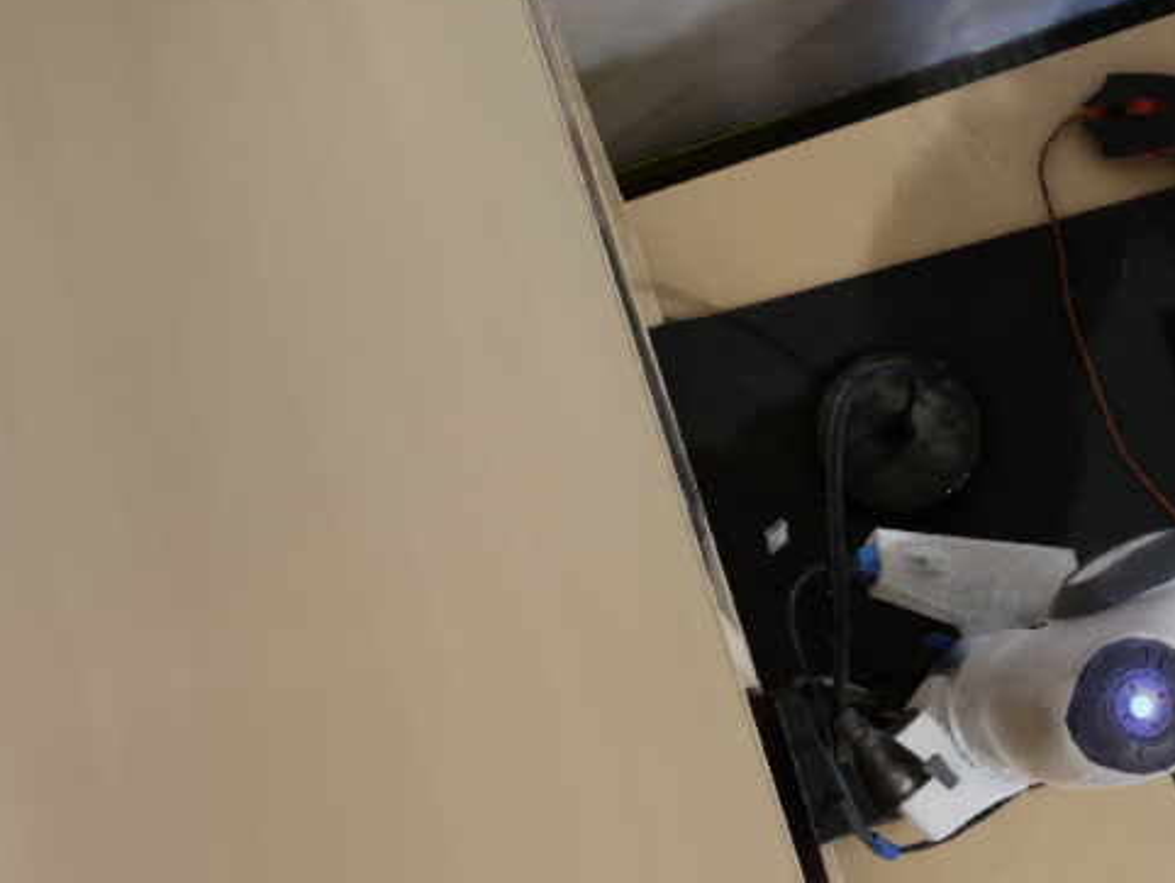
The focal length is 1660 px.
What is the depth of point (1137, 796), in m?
1.177
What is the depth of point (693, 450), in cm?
125.9
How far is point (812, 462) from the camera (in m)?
1.263
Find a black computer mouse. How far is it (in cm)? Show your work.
Location: (1144, 110)
Opposite edges: (1159, 155), (1168, 75)
Span in the image = √((1168 − 1159)² + (155 − 75)²) = 81 px
Physical span ≈ 6.2 cm
Depth = focal length × physical span ÷ span in the image = 1660 × 6.2 ÷ 81 = 127.1 cm
